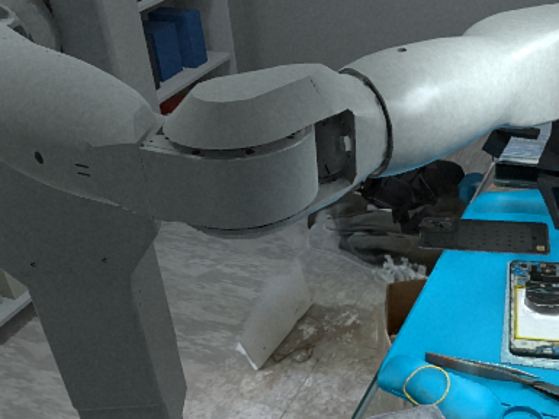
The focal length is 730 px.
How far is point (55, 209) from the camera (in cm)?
102.5
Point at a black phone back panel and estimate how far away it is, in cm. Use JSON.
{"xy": [530, 237], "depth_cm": 93.9}
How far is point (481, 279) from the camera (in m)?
0.875
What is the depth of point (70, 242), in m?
1.059
